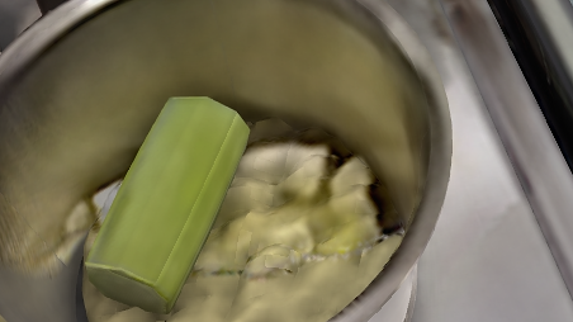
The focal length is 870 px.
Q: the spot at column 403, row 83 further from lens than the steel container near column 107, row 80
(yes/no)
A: no
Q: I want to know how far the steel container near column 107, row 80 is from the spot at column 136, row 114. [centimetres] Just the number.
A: 2.0
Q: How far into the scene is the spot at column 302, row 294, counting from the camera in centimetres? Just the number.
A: 25.6
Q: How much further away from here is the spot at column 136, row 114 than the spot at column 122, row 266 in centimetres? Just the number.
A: 4.5
